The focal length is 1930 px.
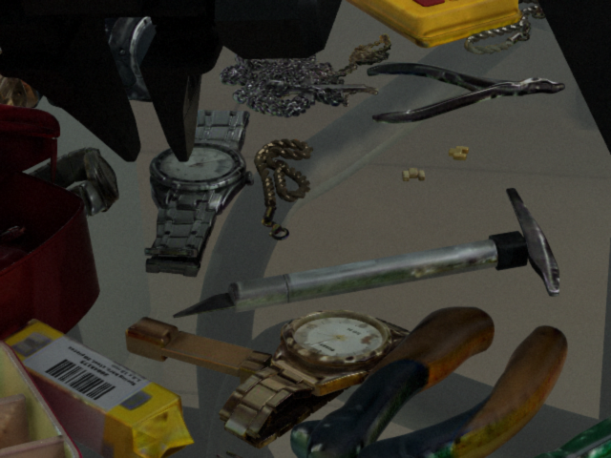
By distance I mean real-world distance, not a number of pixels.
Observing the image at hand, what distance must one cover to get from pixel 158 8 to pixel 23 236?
6.07 inches

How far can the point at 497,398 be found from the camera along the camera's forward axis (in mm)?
730

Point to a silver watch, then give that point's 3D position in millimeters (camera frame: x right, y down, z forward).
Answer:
(211, 156), at (-44, -34, 906)

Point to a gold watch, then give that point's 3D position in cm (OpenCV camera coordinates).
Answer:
(330,339), at (1.0, 4.4, 77.1)

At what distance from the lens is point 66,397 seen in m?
0.737

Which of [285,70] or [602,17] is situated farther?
[285,70]

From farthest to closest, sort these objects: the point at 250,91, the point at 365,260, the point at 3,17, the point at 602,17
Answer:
the point at 250,91 > the point at 365,260 > the point at 3,17 > the point at 602,17

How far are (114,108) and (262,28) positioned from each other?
0.349ft

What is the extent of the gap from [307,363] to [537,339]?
0.092 m

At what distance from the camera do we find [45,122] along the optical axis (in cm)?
85.0

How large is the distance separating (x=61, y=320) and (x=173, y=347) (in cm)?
5.2

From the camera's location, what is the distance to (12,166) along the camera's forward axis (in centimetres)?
84.1

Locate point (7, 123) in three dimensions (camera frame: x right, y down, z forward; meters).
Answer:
(-0.131, -0.046, 0.848)

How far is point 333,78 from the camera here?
101.6 cm

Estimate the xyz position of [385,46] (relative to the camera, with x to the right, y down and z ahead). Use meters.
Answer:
(0.044, -0.100, 1.058)

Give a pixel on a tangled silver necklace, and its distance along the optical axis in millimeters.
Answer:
(284, 73), 1020 millimeters

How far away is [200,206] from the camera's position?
0.878m

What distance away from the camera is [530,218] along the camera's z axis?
88.1cm

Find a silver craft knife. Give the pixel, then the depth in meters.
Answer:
[247, 291], 0.818 meters

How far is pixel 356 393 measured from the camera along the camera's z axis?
2.405ft

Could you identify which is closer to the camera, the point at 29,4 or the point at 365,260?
the point at 29,4
